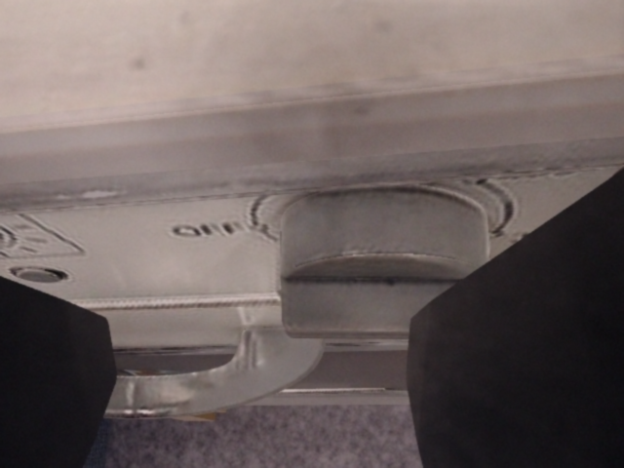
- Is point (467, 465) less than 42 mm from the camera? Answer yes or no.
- no
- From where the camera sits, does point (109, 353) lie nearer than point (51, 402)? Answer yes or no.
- no
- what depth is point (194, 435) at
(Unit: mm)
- 729 mm
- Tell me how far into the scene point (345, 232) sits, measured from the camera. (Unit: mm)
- 121 mm
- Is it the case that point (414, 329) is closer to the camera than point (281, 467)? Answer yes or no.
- yes
